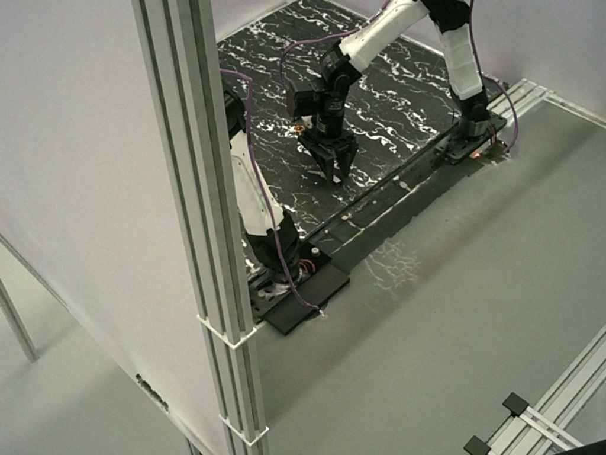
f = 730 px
The distance between the lens and the point at (113, 432) is 6.8 ft.
The z-distance from the camera to the point at (314, 23) is 6.9 ft.
Seen from the camera, of the point at (351, 202) and the point at (115, 418) the further one is the point at (115, 418).
From the camera, the point at (445, 300) is more distant than the point at (240, 368) by 1.9 ft.
The depth of the point at (299, 369) is 4.3 ft.
The direct distance between the point at (299, 369) and the point at (115, 418) works out to 3.3 ft.
